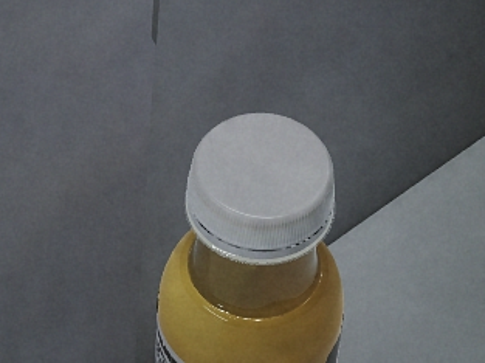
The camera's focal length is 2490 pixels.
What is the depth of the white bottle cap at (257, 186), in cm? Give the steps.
Real size ≈ 3.9 cm
Opposite edges: (187, 186), (334, 186)
Size in pixels = 334 − 187 = 147 px
Distance from the camera = focal length × real size / size in pixels = 2490 × 3.9 / 147 = 66.1 cm
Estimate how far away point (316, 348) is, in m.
0.690
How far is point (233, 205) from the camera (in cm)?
64.8
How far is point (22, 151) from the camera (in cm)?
68.9
